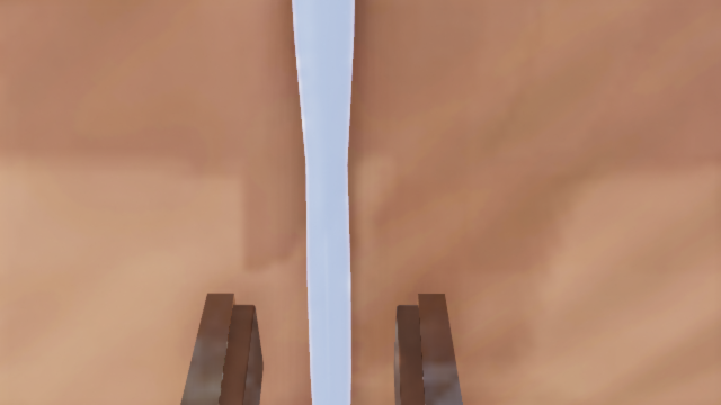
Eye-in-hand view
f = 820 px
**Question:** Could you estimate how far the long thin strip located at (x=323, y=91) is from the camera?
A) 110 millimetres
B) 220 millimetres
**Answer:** A) 110 millimetres

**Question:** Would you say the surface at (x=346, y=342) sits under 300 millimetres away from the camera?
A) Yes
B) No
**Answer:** A) Yes

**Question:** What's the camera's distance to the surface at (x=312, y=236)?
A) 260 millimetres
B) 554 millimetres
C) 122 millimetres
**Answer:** C) 122 millimetres

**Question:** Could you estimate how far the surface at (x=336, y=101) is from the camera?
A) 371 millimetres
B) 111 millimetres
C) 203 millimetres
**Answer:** B) 111 millimetres

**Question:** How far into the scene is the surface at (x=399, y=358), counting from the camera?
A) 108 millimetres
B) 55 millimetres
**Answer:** A) 108 millimetres

